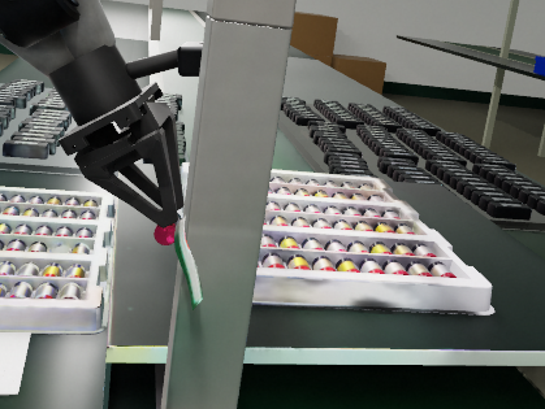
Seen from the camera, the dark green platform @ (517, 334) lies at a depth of 23.4in.
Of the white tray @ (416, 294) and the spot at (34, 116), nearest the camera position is the white tray @ (416, 294).
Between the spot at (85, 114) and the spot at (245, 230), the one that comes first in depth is the spot at (245, 230).
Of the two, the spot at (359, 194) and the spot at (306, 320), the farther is the spot at (359, 194).
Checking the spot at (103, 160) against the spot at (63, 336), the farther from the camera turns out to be the spot at (63, 336).
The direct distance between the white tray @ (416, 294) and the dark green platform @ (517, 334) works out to 3.4in.
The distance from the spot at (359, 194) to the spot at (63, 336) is 15.1in.
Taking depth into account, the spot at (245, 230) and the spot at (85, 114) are 7.6in apart.
